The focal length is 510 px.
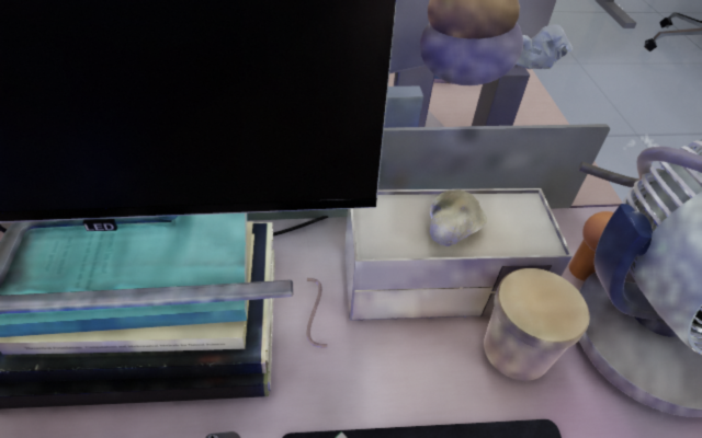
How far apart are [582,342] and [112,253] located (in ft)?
1.835

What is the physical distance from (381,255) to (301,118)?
0.197 meters

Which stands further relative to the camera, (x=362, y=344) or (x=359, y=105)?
(x=362, y=344)

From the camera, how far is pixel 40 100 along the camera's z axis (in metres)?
0.407

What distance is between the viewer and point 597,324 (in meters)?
0.617

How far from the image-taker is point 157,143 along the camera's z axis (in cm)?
44.7

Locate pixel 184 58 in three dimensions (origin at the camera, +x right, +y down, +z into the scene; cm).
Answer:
(-12.8, -12.4, 39.6)

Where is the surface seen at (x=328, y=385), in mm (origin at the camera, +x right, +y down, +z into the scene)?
(-25, 190, 581)

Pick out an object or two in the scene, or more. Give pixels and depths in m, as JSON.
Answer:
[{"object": "beige pot", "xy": [538, 320], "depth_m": 0.534}]

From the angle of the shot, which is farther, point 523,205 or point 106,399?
point 523,205

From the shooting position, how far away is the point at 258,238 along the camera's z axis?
2.185ft

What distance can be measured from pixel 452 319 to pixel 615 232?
22.4 centimetres

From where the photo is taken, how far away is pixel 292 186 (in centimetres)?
49.7

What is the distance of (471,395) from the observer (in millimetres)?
582

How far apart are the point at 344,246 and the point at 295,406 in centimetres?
24.1

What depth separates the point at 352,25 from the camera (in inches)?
15.40

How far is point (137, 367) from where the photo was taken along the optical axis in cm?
53.3

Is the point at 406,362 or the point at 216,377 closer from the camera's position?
the point at 216,377
